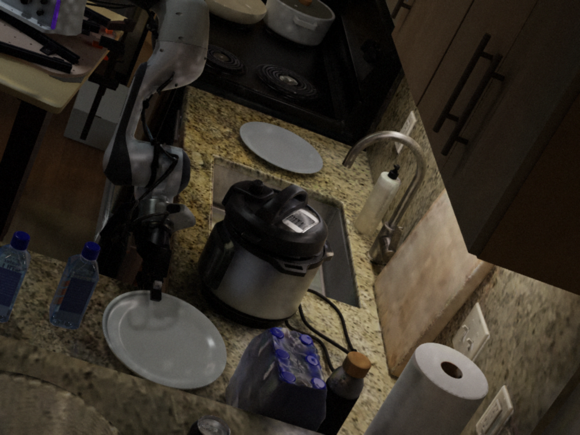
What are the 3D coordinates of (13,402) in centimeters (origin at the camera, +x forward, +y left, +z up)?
(169.2, 43.4, -29.0)

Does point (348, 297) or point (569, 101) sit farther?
point (348, 297)

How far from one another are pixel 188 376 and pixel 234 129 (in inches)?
47.02

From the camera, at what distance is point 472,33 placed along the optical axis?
2022mm

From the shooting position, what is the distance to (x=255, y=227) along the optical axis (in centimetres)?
224.5

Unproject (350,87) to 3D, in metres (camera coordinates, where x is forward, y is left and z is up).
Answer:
(3.489, -0.195, 0.421)

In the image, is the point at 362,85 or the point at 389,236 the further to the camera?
the point at 362,85

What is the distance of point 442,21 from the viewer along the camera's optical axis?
220.7cm

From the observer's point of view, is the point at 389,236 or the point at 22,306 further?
the point at 389,236

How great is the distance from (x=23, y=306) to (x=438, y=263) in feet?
3.052

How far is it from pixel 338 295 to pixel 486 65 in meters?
1.048

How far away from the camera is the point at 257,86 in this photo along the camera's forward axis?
336.7 centimetres

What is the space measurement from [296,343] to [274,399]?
151mm

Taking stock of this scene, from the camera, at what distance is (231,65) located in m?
3.383

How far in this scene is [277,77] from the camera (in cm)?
344.8

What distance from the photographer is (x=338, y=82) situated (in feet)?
11.883

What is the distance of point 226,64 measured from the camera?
3.371 meters
